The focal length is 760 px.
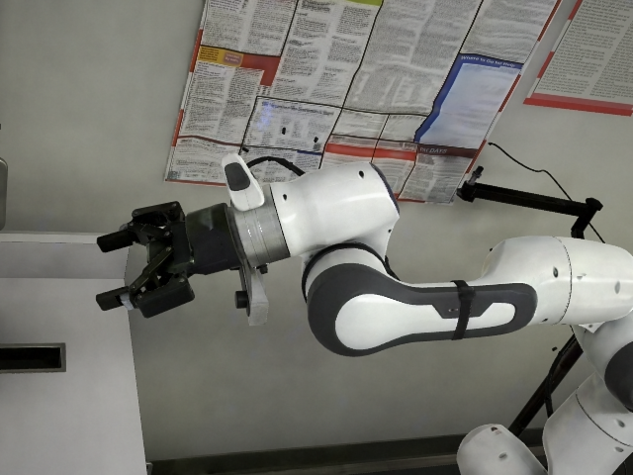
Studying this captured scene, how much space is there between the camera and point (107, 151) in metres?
1.438

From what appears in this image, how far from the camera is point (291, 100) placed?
1462 mm

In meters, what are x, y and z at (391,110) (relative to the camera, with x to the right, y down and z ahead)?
(0.152, -0.259, 1.543)

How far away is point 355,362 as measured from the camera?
6.980 ft

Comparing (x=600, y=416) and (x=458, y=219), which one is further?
(x=458, y=219)

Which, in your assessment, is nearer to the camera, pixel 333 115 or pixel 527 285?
pixel 527 285

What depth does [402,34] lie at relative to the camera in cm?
142.4

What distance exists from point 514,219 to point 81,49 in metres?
1.112

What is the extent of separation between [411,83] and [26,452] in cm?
98.3

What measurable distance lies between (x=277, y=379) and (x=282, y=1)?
111.3 cm

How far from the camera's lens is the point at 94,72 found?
132.0 cm

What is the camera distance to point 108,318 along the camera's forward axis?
153.9 centimetres

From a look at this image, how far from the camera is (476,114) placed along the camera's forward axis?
1.610 m

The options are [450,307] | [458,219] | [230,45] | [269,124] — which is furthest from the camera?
[458,219]

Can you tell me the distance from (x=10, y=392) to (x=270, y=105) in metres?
0.710

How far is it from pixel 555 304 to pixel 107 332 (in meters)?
0.946

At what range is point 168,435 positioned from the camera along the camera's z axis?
2130 mm

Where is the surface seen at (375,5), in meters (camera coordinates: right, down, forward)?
(0.106, -0.419, 1.367)

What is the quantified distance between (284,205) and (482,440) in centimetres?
56.9

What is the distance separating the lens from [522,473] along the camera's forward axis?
112.1 centimetres

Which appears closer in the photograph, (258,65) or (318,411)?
(258,65)

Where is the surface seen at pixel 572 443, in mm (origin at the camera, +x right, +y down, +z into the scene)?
(354, 286, 1047)

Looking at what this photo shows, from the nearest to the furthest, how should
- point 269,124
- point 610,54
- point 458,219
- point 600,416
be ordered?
point 600,416, point 269,124, point 610,54, point 458,219
